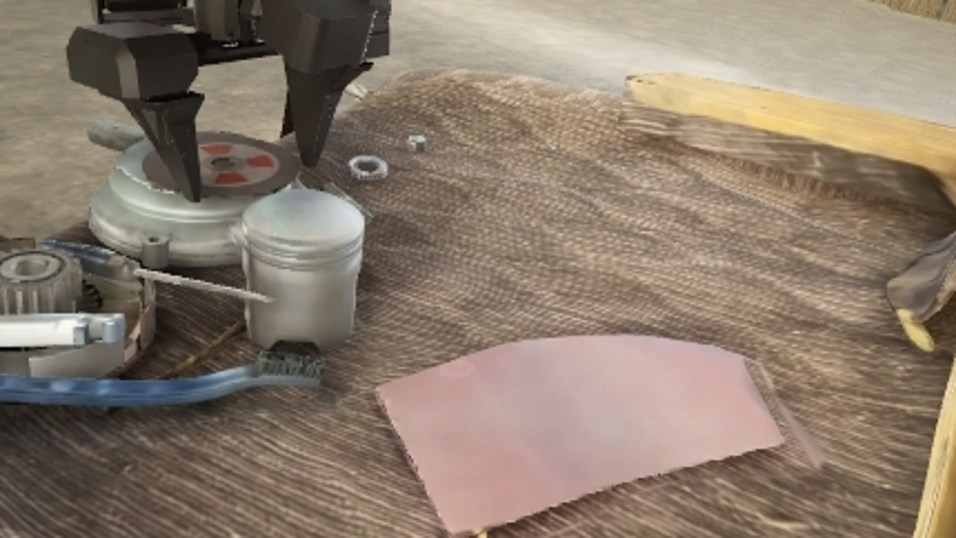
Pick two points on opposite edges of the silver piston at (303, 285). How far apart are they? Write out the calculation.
Real span ~ 7.9 cm
Edge pixels: (303, 188), (303, 342)
Apparent span = 342 - 188 = 154 px
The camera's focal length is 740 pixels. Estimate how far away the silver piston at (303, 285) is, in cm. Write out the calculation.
Distance = focal length * real span / apparent span = 740 * 7.9 / 154 = 38.0 cm
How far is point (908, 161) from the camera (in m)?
0.550
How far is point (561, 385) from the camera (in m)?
0.354
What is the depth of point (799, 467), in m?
0.321
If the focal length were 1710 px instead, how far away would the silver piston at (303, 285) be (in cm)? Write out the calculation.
Distance = focal length * real span / apparent span = 1710 * 7.9 / 154 = 87.7 cm
